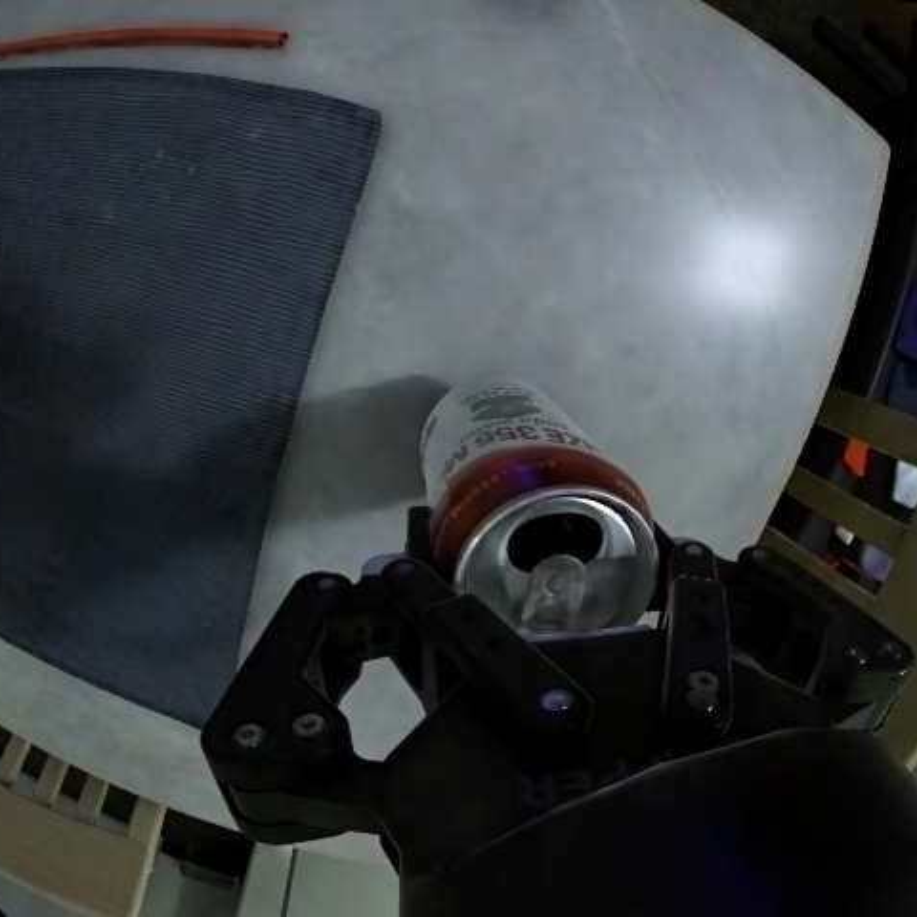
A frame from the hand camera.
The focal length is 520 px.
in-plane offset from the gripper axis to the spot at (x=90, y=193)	22.0 centimeters to the left, 14.6 centimeters up.
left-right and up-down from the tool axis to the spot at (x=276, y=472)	11.3 centimeters to the left, 2.0 centimeters down.
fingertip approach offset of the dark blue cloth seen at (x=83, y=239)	10.8 centimeters.
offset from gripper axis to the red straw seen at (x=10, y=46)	29.8 centimeters to the left, 27.0 centimeters up.
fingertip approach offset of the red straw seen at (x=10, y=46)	10.3 centimeters.
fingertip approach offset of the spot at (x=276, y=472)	10.6 centimeters.
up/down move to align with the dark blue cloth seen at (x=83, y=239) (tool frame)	12.0 centimeters up.
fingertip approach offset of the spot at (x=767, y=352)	10.8 centimeters.
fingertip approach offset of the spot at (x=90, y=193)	10.8 centimeters.
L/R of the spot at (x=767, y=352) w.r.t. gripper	Right.
